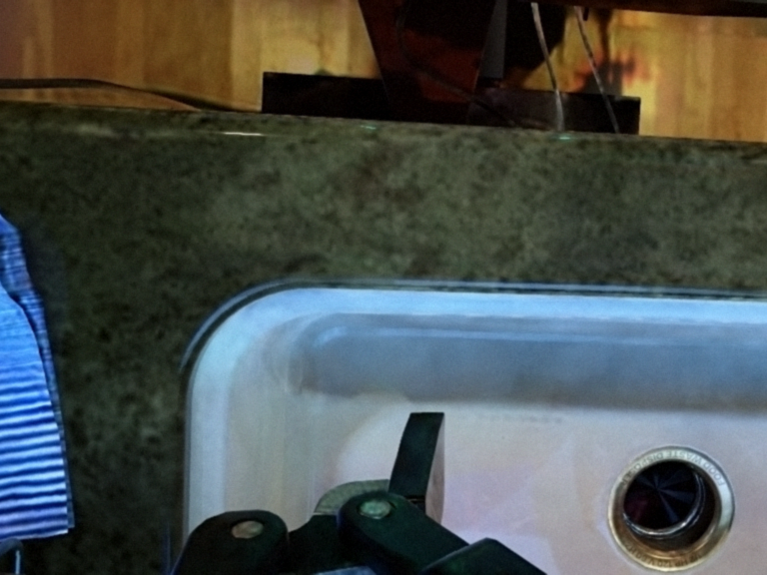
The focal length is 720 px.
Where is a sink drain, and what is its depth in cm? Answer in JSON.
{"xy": [673, 526], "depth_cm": 70.3}
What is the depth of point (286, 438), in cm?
59.5
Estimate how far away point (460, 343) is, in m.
0.62
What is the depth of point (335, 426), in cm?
61.9
